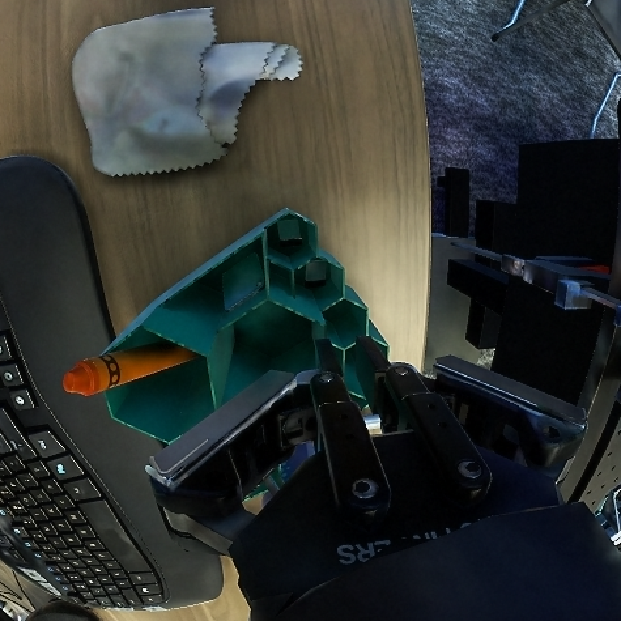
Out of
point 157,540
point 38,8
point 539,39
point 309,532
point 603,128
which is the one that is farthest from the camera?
point 603,128

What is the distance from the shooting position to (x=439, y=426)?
0.09 m

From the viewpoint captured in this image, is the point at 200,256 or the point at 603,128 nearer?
the point at 200,256

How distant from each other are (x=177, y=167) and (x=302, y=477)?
0.18 meters

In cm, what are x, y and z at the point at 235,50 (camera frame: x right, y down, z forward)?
(-3.8, -15.1, 16.7)

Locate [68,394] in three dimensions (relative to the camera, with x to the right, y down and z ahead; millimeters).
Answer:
(-162, 55, 198)

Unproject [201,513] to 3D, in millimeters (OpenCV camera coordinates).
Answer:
(-25, 48, 73)

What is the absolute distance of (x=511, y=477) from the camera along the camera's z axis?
2.94 inches

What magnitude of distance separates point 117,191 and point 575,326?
0.46 m

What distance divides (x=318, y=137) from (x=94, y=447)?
257mm

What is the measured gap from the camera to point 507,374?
1.545 feet

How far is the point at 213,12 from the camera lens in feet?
0.53

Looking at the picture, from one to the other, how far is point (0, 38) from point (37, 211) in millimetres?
156

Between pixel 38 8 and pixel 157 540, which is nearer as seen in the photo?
pixel 38 8

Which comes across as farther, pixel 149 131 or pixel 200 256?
pixel 200 256

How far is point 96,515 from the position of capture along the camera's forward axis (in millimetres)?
223

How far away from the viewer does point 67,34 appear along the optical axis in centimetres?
14.8

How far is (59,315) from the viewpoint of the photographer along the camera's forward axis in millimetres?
184

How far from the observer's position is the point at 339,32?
174 mm

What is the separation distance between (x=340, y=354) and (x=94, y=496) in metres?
0.22

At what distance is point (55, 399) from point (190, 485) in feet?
0.62

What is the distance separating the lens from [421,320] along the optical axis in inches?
9.40

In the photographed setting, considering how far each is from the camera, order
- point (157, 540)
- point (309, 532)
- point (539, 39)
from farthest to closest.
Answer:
point (539, 39) → point (157, 540) → point (309, 532)
